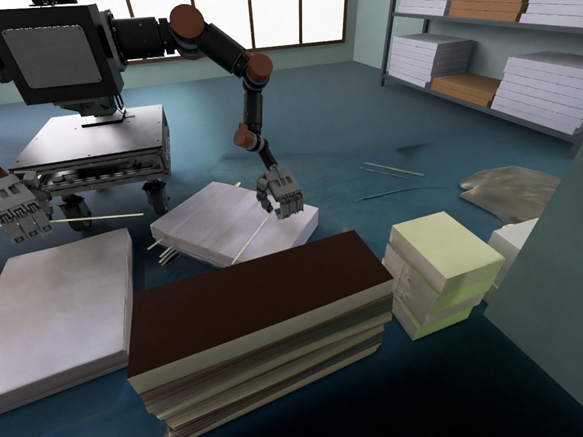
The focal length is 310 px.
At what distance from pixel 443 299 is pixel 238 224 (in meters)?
0.760

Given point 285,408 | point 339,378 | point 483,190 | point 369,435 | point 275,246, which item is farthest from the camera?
point 483,190

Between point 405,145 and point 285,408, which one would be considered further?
point 405,145

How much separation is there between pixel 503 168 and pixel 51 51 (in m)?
1.901

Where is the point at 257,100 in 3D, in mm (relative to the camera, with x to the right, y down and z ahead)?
(-134, -459, 1192)

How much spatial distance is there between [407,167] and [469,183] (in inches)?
13.08

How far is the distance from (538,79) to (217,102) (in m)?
2.385

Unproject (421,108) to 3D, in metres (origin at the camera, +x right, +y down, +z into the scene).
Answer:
(1.066, -0.898, 2.505)

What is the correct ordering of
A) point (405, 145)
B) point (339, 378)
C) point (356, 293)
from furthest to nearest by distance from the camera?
point (405, 145), point (339, 378), point (356, 293)

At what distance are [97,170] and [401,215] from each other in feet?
4.395

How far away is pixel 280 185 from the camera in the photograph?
1.137m

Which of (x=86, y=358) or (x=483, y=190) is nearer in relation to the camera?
(x=86, y=358)

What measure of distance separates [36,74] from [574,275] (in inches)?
65.37

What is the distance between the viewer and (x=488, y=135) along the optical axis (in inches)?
80.45

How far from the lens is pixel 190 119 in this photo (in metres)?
2.467

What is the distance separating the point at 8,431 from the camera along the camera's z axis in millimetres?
745

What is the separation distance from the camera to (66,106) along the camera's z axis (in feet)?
3.819

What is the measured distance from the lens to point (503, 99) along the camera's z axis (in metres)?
2.023

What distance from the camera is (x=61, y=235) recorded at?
1.341 meters

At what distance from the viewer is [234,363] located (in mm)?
602

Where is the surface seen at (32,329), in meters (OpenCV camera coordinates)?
(-0.739, 0.318, 0.872)

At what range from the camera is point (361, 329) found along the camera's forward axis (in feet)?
2.407

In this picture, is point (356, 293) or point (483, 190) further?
point (483, 190)
